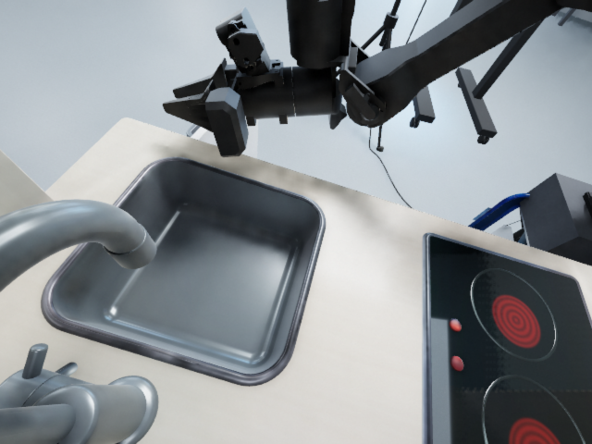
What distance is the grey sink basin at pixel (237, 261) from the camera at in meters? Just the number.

0.368

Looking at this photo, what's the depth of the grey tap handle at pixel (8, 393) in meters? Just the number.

0.159

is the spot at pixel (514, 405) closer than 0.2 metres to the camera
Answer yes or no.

no

